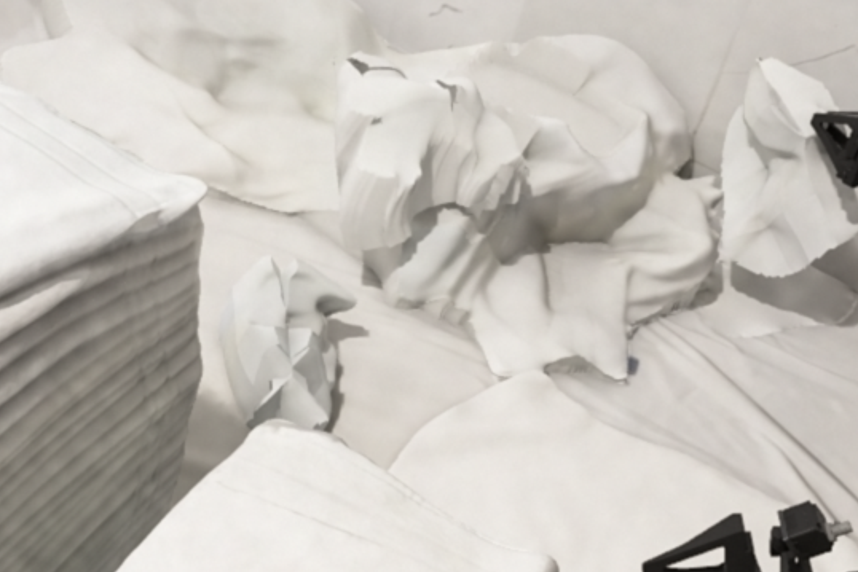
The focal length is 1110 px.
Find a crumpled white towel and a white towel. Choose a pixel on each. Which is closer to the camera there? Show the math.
Crumpled white towel: at (381, 155), depth ≈ 115.8 cm
White towel: at (769, 169), depth ≈ 135.8 cm
Comparison: 115.8 < 135.8
Closer: crumpled white towel
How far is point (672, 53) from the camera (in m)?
1.51
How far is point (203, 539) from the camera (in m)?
0.63
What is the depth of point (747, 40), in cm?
144.6
